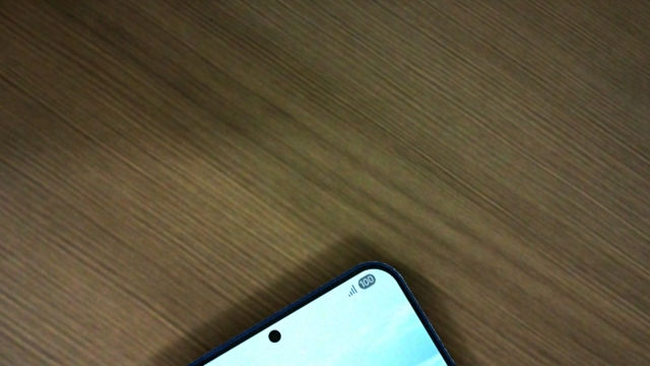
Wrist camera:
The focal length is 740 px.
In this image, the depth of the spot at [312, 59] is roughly 23.2 cm.
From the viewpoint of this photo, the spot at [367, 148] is 22.6 cm away.
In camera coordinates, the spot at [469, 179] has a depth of 22.9 cm.
